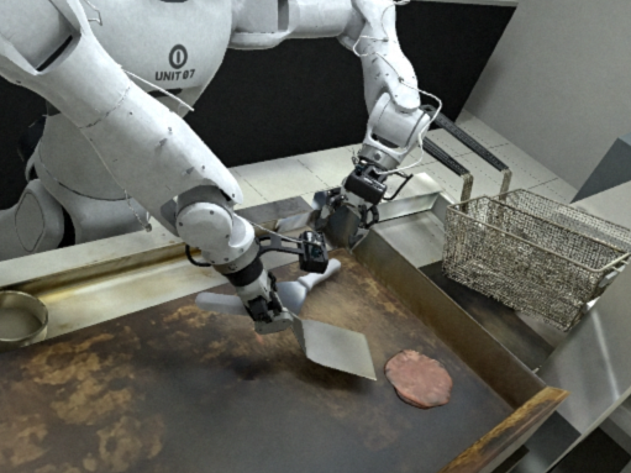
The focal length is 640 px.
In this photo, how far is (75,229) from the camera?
4.085 ft

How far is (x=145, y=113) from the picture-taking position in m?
0.732

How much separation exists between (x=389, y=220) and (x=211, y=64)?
29.00 inches

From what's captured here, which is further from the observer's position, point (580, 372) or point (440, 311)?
point (440, 311)

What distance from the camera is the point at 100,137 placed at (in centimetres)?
72.5

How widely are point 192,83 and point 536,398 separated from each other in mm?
786

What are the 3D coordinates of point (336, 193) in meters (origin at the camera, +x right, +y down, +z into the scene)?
(0.039, -0.079, 1.202)

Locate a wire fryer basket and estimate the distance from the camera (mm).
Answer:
(445, 161), 1402 mm

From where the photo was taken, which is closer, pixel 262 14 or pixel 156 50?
pixel 156 50

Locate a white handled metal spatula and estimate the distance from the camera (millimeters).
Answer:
(346, 346), 1088 millimeters

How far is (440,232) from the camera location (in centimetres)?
173.1

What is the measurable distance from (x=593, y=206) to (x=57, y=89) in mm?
1881

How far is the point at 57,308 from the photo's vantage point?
1026 millimetres

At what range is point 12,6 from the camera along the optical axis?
0.630 meters

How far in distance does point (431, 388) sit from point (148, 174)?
2.100 feet

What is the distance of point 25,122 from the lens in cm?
224.4

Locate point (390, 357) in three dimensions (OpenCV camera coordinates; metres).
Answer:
(0.137, 0.221, 1.152)

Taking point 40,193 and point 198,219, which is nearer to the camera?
point 198,219

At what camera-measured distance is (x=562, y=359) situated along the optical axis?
3.861ft
